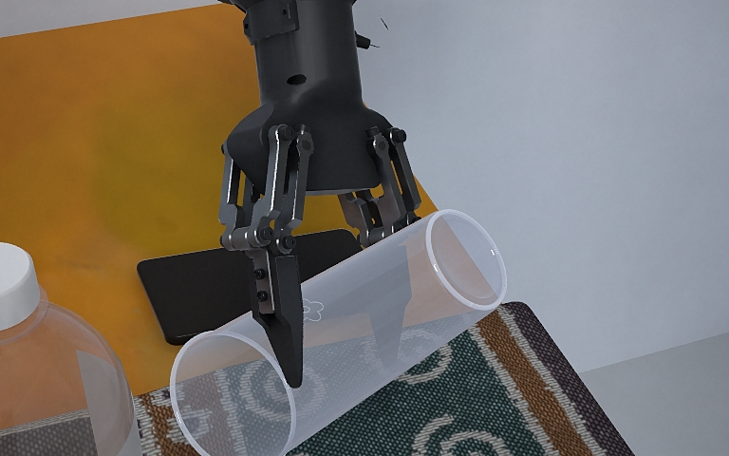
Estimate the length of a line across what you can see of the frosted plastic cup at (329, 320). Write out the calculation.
Actual span ≈ 6.1 cm
Endpoints: (308, 279), (369, 396)
Apparent span = √((369 - 308)² + (396 - 279)²) = 132 px
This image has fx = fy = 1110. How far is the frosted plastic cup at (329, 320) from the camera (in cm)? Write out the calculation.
Depth = focal length × actual span / apparent span = 1110 × 6.1 / 132 = 51.3 cm
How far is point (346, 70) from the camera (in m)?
0.521
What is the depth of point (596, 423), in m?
0.634
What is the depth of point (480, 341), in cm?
68.5
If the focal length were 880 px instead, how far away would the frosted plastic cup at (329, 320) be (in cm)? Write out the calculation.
Depth = focal length × actual span / apparent span = 880 × 6.1 / 132 = 40.7 cm
